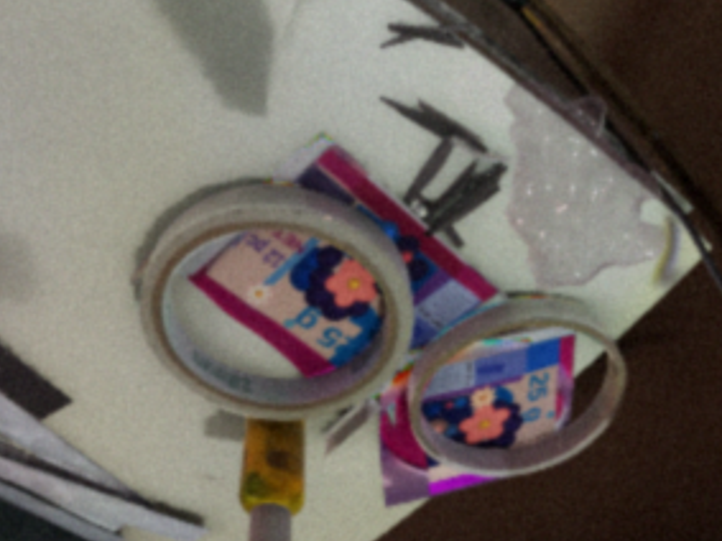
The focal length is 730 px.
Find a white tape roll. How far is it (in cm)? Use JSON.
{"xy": [445, 350], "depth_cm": 25.3}
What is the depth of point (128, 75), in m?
0.212
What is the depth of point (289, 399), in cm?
26.9
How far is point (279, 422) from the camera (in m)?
0.273
